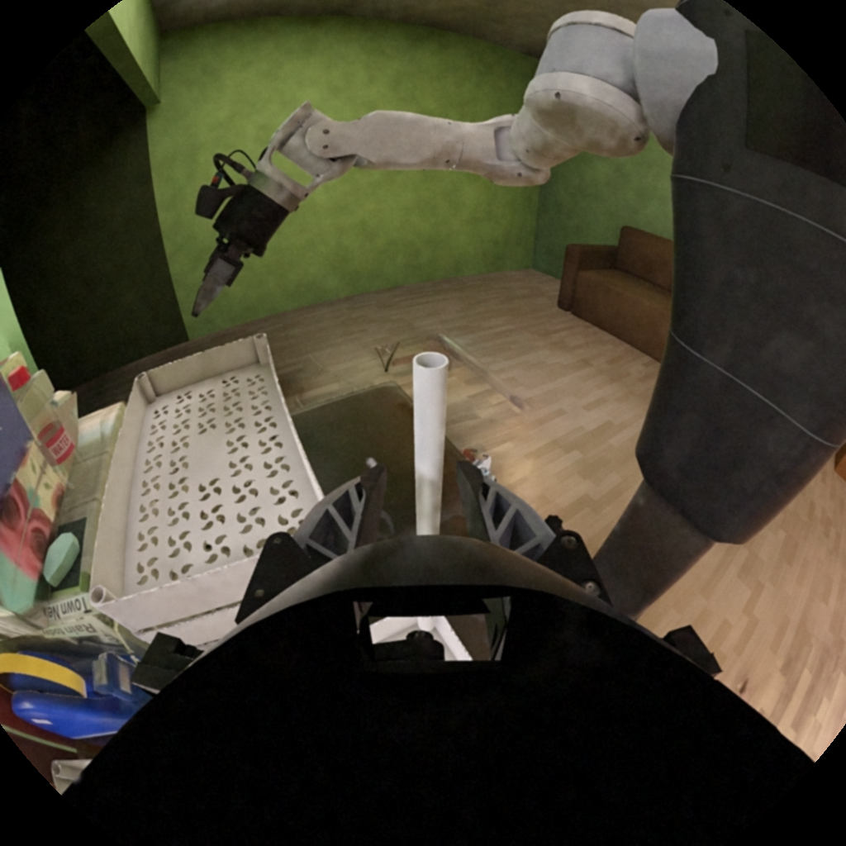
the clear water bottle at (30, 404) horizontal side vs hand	left
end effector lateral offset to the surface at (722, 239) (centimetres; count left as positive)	-17.6
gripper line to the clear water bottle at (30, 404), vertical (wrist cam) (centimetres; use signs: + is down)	-1.9
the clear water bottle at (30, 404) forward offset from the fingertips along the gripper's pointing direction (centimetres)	5.5
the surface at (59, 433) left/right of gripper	left
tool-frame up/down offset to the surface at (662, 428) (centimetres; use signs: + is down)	2.2
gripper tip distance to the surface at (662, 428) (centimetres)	20.9
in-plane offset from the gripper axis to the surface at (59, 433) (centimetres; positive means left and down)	[37.3, 2.3]
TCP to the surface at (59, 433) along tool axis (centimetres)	7.5
